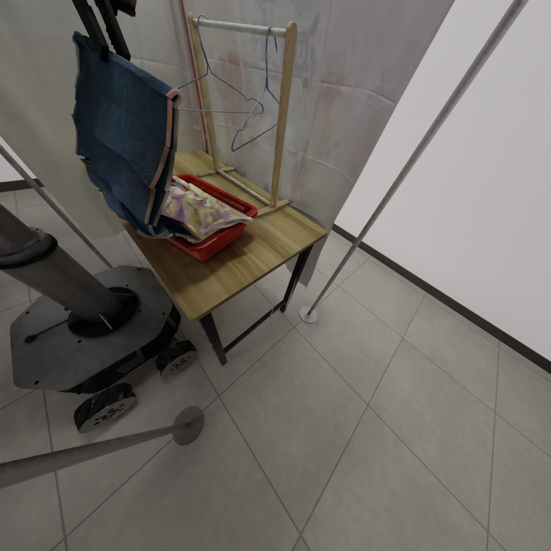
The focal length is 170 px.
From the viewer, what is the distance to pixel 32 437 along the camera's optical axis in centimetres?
71.0

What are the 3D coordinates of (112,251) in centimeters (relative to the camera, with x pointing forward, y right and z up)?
(137.4, -134.9, 20.1)

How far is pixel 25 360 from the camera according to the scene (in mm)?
623

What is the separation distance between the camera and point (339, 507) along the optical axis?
71.4 cm

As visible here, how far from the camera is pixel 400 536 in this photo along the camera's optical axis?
2.268 ft

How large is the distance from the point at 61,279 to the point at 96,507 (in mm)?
873

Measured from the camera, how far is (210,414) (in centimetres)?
83.8

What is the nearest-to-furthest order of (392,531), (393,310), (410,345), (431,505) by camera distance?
(392,531) → (431,505) → (410,345) → (393,310)

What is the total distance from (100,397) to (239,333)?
2.125ft

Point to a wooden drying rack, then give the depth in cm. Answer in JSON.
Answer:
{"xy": [291, 29], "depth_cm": 37.1}

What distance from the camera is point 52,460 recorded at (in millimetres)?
221

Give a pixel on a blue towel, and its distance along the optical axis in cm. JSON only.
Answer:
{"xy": [115, 117], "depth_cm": 29.2}

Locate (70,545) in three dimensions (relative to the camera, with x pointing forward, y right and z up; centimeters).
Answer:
(57.6, -71.1, -93.7)

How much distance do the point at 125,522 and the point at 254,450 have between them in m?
0.496

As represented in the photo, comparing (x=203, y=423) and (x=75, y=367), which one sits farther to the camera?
(x=203, y=423)

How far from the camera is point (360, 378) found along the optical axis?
41.19 inches

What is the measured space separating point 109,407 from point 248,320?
28.90 inches

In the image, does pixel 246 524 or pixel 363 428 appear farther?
pixel 363 428

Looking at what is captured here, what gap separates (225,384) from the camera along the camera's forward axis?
0.926 metres

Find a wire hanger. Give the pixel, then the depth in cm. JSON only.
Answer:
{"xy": [259, 98], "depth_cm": 46.0}
